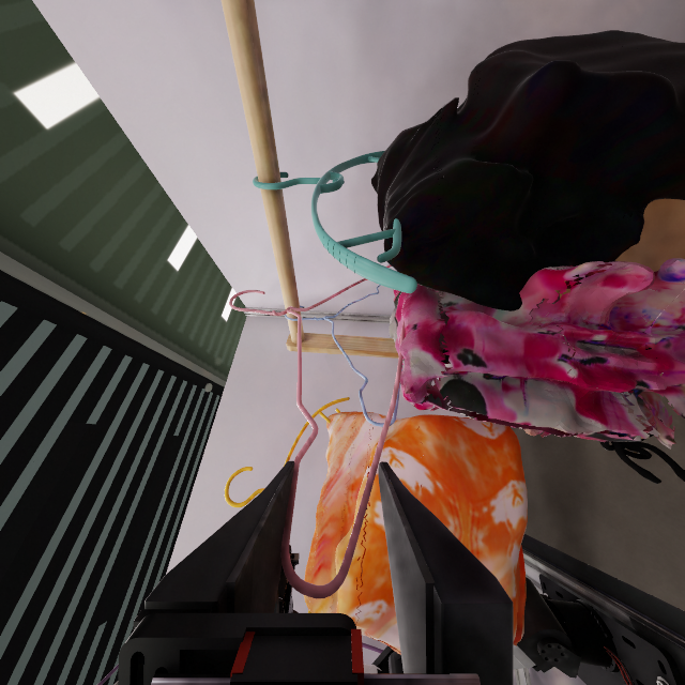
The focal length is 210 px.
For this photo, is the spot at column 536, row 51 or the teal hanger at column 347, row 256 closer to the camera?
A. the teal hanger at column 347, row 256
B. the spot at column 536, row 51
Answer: A
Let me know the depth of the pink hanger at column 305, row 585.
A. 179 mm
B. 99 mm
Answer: B
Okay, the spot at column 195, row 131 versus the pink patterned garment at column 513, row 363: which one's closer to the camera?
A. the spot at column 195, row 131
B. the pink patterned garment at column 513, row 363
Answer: B
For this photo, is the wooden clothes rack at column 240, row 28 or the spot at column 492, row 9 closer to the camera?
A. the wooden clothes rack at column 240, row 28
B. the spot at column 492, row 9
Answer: A
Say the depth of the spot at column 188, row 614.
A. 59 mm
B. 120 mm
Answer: A
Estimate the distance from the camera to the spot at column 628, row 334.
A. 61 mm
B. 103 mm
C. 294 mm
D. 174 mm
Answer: D
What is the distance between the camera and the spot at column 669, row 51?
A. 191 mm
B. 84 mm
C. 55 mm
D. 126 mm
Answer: A
